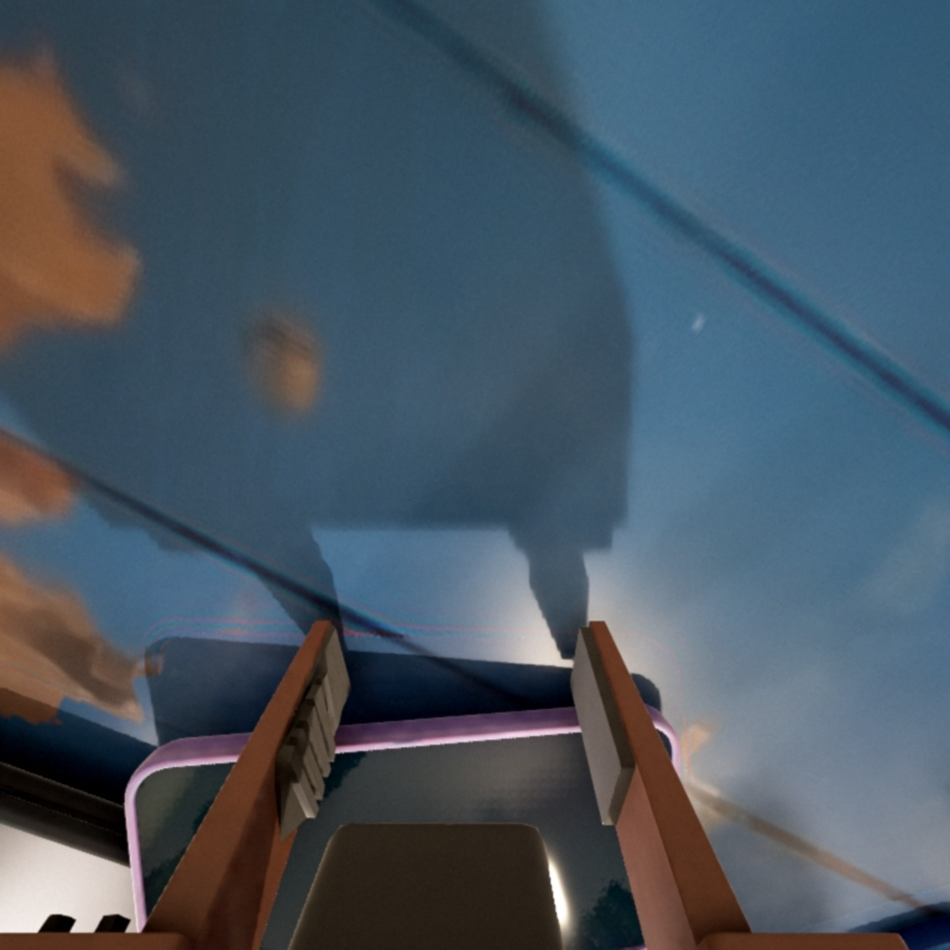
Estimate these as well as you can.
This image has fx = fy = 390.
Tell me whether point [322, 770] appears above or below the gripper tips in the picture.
below

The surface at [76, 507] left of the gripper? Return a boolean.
true

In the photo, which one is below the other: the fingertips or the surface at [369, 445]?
the fingertips

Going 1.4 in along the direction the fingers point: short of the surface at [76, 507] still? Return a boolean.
false

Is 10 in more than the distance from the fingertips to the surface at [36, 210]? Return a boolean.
true

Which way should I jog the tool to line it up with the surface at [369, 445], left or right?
left

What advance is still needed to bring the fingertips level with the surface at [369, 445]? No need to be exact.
2 cm

